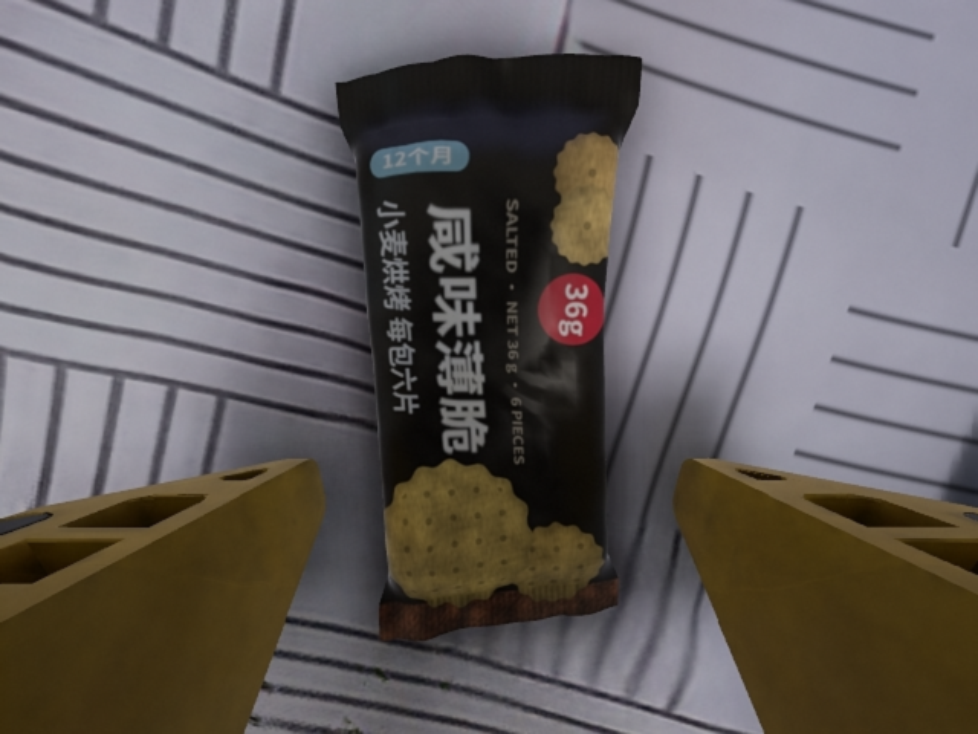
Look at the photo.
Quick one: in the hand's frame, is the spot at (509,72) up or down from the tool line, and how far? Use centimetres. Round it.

up by 8

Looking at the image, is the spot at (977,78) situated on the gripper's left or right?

right

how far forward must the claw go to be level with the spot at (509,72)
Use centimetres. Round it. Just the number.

3

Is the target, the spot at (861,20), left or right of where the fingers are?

right

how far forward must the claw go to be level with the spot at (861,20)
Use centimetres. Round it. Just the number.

5

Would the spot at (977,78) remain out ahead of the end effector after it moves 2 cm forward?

yep

